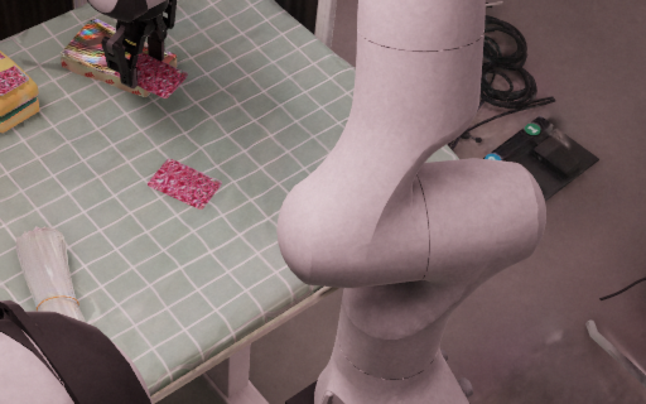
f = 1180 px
the pink mottled card near [164, 76] to the yellow sponge near [10, 104] straight line: 0.2 m.
point [43, 265] ↔ point [519, 181] distance: 0.6 m.
camera range to the yellow sponge near [10, 104]: 1.6 m.
point [305, 125]–point [464, 70] distance: 0.7 m.
